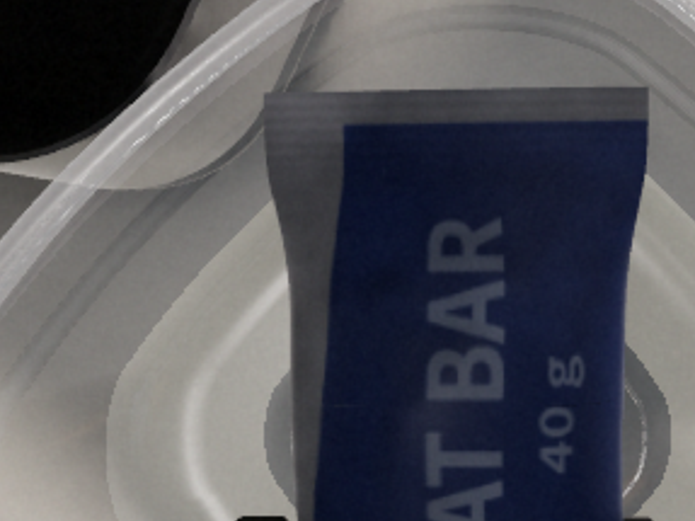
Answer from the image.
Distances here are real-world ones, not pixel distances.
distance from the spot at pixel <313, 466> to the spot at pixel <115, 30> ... 7.0 cm
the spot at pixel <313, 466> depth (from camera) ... 6.1 cm
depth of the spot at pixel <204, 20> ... 8.3 cm
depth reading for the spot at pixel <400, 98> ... 6.4 cm
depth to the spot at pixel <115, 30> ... 8.1 cm
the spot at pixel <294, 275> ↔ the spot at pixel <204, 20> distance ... 4.6 cm
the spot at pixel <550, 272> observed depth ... 5.3 cm
